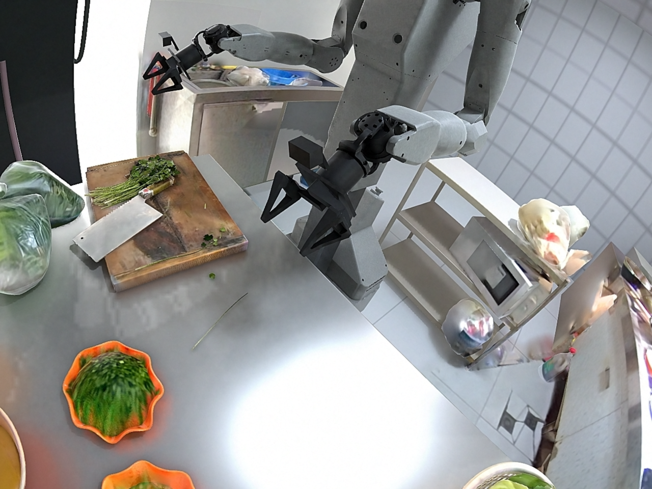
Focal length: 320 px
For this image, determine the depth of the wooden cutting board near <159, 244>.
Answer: 0.591 meters
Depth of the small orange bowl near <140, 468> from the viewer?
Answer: 0.303 meters
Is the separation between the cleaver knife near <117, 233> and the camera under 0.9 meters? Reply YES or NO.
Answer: YES
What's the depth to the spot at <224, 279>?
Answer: 0.620 meters
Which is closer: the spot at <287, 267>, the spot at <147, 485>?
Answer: the spot at <147, 485>
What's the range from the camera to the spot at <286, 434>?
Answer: 0.439 meters
